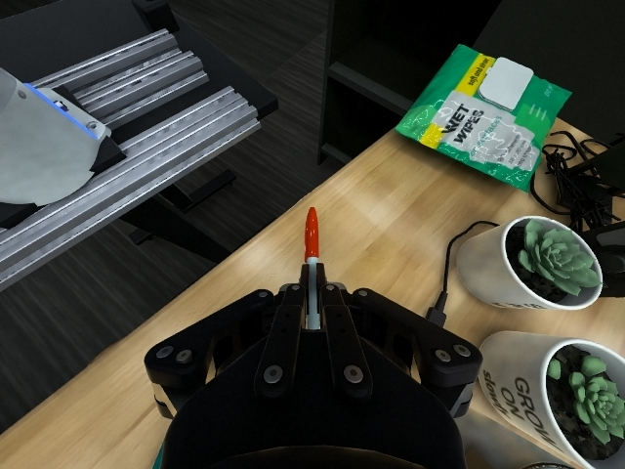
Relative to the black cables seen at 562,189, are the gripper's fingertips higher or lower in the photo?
lower
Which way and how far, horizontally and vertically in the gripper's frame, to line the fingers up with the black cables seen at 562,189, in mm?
right by 305 mm, up by 65 mm
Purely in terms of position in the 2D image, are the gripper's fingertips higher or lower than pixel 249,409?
higher
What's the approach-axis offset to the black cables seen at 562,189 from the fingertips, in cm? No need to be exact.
~10 cm
